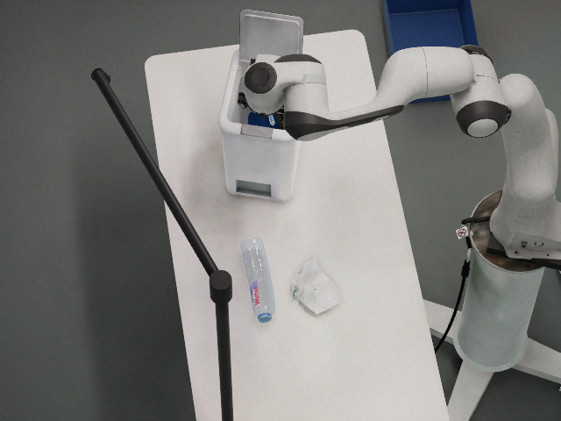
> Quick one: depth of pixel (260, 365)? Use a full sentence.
Measured from the camera, pixel (260, 365) is 4.43 m away.
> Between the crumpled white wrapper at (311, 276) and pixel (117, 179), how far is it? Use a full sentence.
A string stretched from pixel (117, 179) to the crumpled white wrapper at (311, 276) would measure 1.19 m.
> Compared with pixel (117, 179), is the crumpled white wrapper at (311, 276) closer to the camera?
yes
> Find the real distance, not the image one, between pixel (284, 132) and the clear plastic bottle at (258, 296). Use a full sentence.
distance from pixel (284, 132) to the clear plastic bottle at (258, 296) is roughly 0.41 m
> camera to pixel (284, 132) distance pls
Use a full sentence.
Seen from the camera, pixel (284, 132) lies at a depth of 4.36 m.
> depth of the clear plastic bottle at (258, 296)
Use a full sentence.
The clear plastic bottle at (258, 296) has a depth from the camera of 4.46 m.
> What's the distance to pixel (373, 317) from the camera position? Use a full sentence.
From where the picture was taken, pixel (373, 317) is about 4.49 m away.
